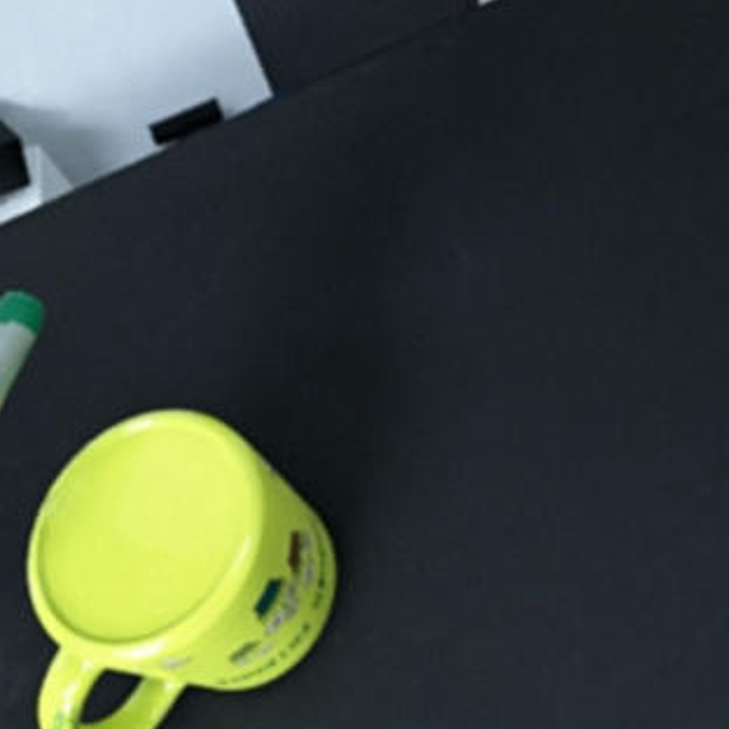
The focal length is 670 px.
Input: Please work out how wide the yellow cup is. Report lengths in centimeters. Leave out the unit.
Output: 9.5
